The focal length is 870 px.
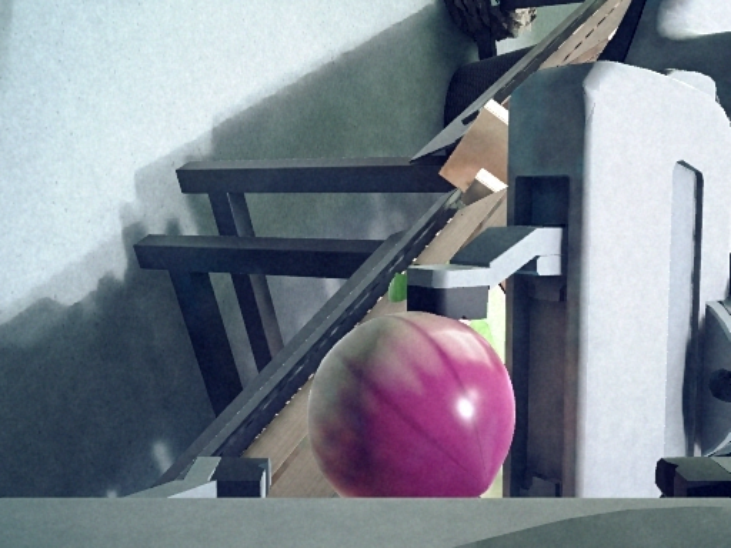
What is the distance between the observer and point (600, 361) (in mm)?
258

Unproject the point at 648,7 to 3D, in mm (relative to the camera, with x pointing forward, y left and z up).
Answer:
(422, -137, 129)

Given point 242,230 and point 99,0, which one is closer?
point 99,0

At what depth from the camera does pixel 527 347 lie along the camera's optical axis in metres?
0.28

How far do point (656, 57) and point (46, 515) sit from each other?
1.161 ft

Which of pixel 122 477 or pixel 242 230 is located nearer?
pixel 122 477

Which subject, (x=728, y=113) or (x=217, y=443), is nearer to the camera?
(x=728, y=113)

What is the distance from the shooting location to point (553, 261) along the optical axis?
0.26 metres

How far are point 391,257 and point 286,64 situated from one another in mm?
618

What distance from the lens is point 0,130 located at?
0.80 metres

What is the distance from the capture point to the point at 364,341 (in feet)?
0.74

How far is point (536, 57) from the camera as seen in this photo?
962 mm

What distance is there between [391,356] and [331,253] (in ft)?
2.05

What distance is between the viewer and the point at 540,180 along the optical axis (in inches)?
10.84

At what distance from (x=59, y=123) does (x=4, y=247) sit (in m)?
0.14

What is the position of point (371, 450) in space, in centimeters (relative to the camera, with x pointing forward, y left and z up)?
(21.4, -0.2, -4.3)

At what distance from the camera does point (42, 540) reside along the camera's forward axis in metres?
0.11
